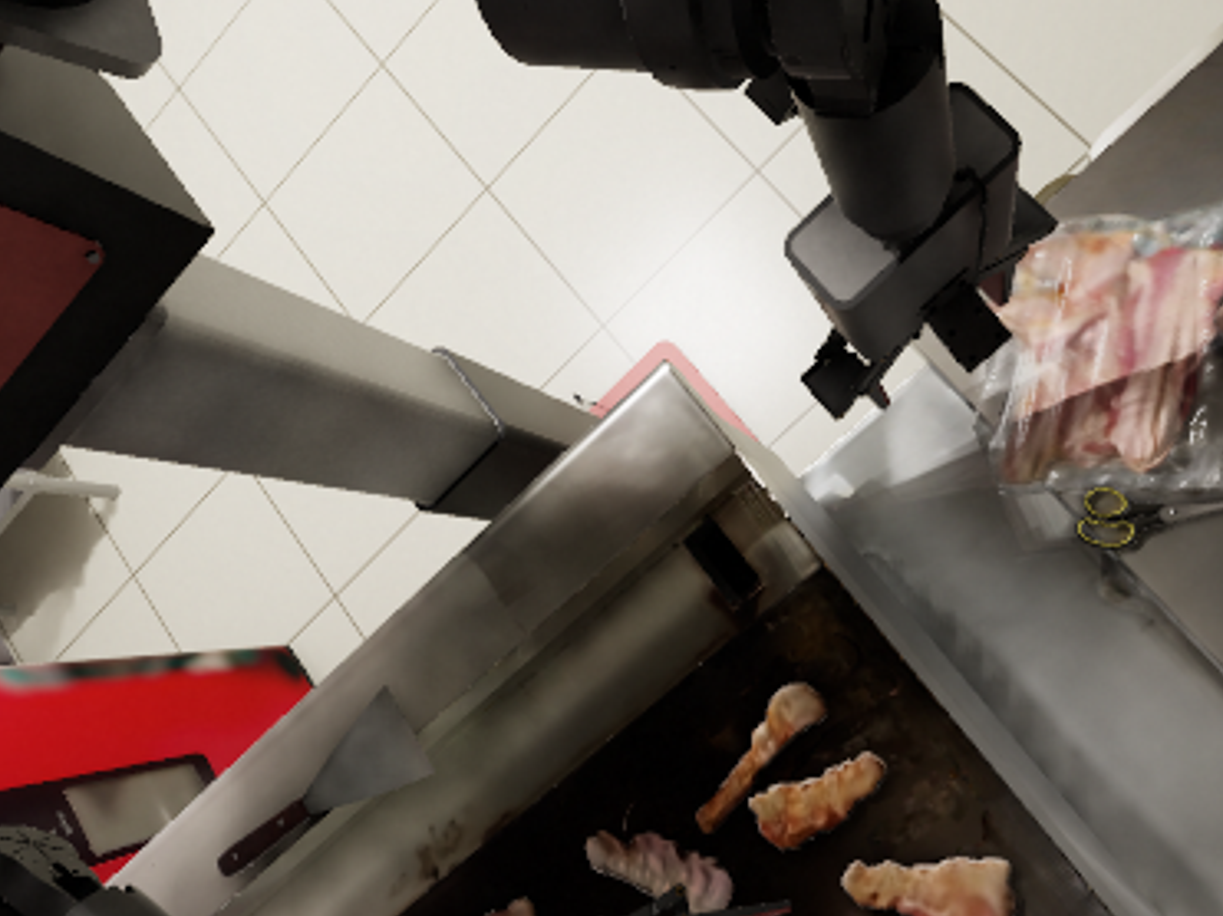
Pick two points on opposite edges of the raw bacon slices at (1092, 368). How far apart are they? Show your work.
True size: about 21.8 cm
Edges: (1092, 238), (1092, 461)
Size in the image = 461 - 238 = 223 px
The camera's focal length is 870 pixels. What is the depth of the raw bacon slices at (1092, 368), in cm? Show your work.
Distance = focal length * true size / size in the image = 870 * 21.8 / 223 = 85.0 cm
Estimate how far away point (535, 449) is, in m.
1.13
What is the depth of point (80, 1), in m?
0.44
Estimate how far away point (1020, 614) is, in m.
1.00
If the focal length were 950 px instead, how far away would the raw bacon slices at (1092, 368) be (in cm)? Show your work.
Distance = focal length * true size / size in the image = 950 * 21.8 / 223 = 92.9 cm
